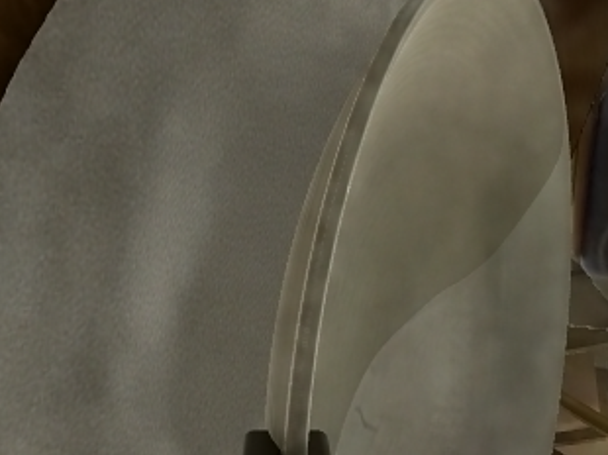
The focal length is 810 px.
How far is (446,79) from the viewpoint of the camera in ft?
0.747

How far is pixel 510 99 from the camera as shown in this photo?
264mm

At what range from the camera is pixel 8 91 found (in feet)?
0.495

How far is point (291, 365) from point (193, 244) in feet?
0.283

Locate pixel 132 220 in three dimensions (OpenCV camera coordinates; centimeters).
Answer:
(-3.9, -0.1, 18.3)

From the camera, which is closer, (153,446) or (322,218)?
(322,218)

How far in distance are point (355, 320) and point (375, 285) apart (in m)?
0.014

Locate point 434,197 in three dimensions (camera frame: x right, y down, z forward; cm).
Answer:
(3.8, -0.9, 23.9)

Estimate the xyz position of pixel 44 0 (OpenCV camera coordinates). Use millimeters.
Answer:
(-54, -47, 171)

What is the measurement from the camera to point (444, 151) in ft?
0.792

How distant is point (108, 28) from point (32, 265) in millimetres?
54

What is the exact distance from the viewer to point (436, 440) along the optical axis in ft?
0.838

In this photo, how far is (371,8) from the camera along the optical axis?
28.4 cm

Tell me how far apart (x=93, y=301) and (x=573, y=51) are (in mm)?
429

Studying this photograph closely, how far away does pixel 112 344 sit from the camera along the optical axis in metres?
0.179

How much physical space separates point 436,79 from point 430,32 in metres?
0.026

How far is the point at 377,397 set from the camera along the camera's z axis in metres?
0.210

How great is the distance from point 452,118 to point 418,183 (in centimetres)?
2.7

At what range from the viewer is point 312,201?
14.8 cm
